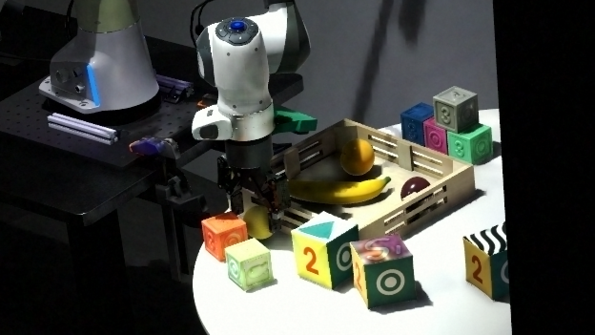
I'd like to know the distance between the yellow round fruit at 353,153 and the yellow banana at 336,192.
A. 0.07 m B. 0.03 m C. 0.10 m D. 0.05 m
C

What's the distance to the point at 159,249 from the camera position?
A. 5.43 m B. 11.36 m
A

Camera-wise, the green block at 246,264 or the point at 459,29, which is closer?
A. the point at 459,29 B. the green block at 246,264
B

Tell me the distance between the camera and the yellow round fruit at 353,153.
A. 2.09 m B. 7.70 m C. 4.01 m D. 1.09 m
C

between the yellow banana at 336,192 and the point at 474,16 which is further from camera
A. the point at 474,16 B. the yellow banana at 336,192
A

